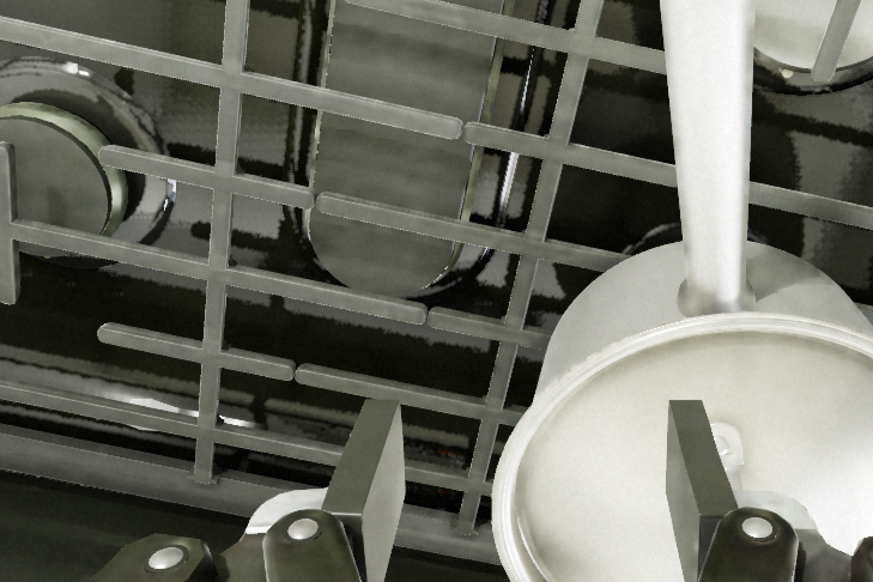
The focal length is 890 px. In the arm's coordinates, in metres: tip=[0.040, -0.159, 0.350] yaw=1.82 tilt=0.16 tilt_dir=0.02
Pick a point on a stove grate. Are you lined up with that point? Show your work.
Stove grate: at (441, 526)
Where the gripper would land: (561, 48)
Error right in the image ≈ -0.066 m
Error up in the image ≈ -0.261 m
Image right, in the arm's axes = (cos(yaw), sin(yaw)) = (cos(1.82), sin(1.82)) = (-0.247, 0.969)
Image up, in the arm's axes = (-sin(yaw), cos(yaw)) = (-0.969, -0.247)
Move = error right * image right + error up * image up = -0.066 * (-0.247, 0.969) + (-0.261) * (-0.969, -0.247) = (0.269, 0.001) m
Goal = tip + move = (0.040, -0.159) + (0.269, 0.001) = (0.309, -0.158) m
Distance to move = sqrt(0.269^2 + 0.001^2) = 0.269 m
Lined up (within 0.02 m)? 0.269 >= 0.02, so no
